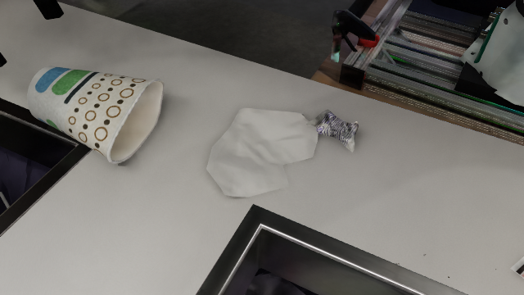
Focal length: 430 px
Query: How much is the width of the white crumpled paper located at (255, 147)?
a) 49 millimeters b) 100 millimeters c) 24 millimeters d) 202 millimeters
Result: b)
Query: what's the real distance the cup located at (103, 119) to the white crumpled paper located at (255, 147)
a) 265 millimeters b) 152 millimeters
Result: b)
